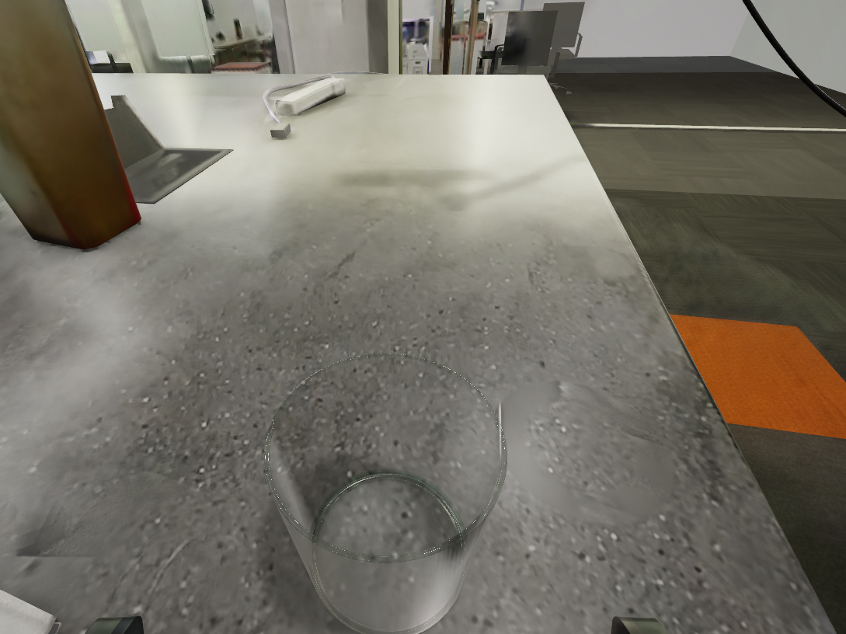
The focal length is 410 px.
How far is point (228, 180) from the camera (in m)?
0.587
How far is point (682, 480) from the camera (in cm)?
21.7
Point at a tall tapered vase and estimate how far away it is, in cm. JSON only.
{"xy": [26, 144], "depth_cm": 36.5}
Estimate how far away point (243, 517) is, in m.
0.211
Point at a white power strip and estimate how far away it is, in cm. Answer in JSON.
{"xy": [336, 85], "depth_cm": 98.2}
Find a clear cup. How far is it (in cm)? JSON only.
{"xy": [423, 463], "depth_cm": 20.7}
